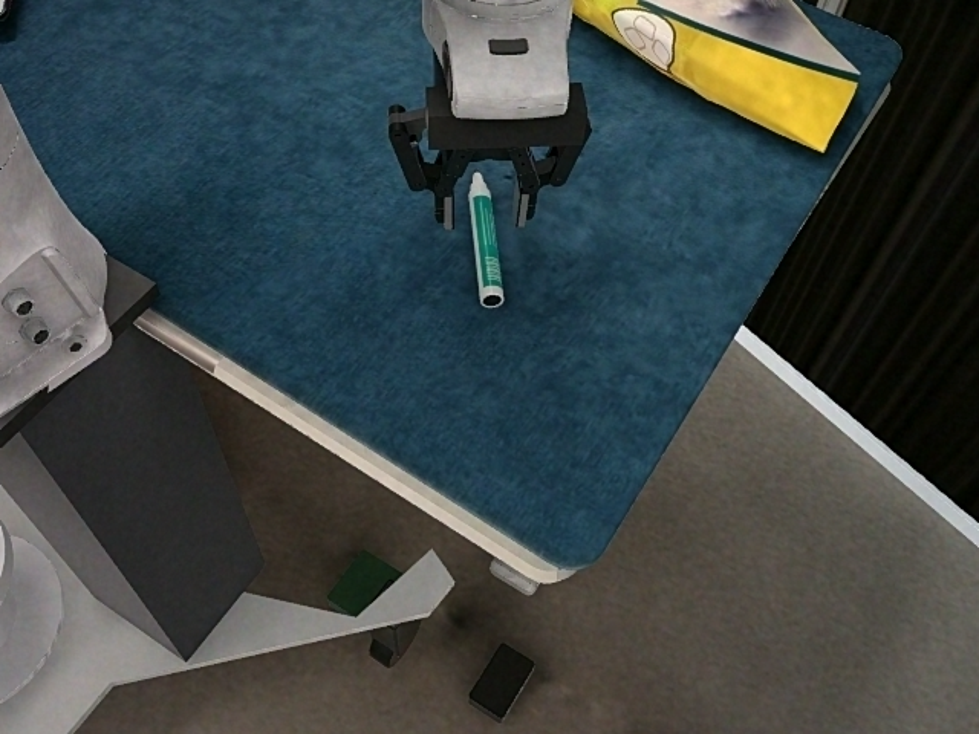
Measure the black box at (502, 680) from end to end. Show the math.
Actual span ≈ 8.7 cm
Endpoints: (483, 712), (520, 653)
Span in the image = √((520 − 483)² + (712 − 653)²) = 70 px
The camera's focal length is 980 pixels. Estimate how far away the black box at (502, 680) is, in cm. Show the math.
Distance from the camera = focal length × actual span / span in the image = 980 × 8.7 / 70 = 121.8 cm
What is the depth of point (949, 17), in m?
1.005
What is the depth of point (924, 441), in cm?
136.7
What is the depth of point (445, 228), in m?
0.723
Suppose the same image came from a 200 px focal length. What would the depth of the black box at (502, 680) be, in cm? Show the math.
Distance from the camera = focal length × actual span / span in the image = 200 × 8.7 / 70 = 24.9 cm
